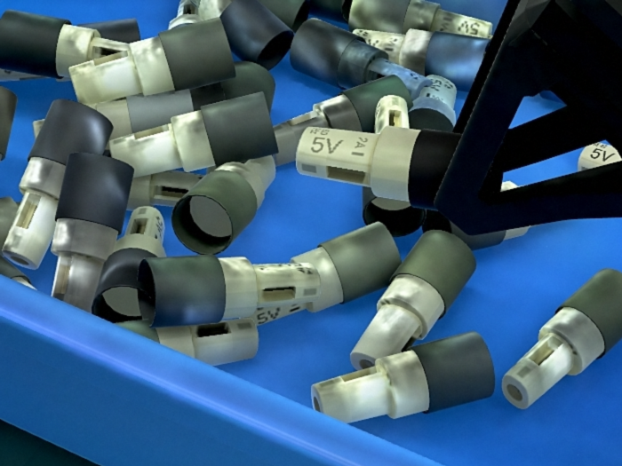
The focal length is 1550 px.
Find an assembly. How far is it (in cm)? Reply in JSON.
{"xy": [567, 342], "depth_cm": 50.2}
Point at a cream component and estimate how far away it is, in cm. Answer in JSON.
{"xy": [388, 165], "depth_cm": 42.6}
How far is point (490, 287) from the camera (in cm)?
54.2
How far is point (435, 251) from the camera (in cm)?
52.1
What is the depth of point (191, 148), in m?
0.53
